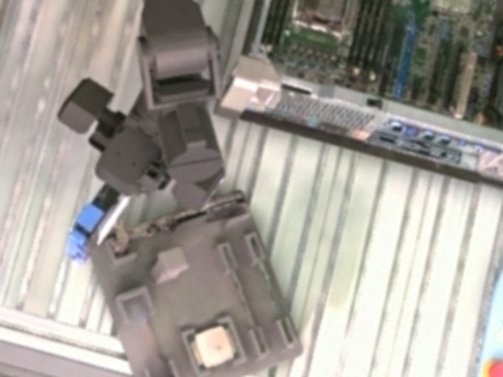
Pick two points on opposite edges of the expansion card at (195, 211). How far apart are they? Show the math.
True size ≈ 16.2 cm
Opposite edges: (115, 240), (241, 195)
Size in the image = √((241 - 115)² + (240 - 195)²) = 134 px
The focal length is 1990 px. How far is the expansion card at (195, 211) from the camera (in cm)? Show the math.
Depth = focal length × true size / size in the image = 1990 × 16.2 / 134 = 240.6 cm
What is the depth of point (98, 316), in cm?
244.1
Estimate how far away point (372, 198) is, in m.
2.505
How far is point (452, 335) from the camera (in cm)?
247.0
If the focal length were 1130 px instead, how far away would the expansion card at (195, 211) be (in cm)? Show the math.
Depth = focal length × true size / size in the image = 1130 × 16.2 / 134 = 136.6 cm
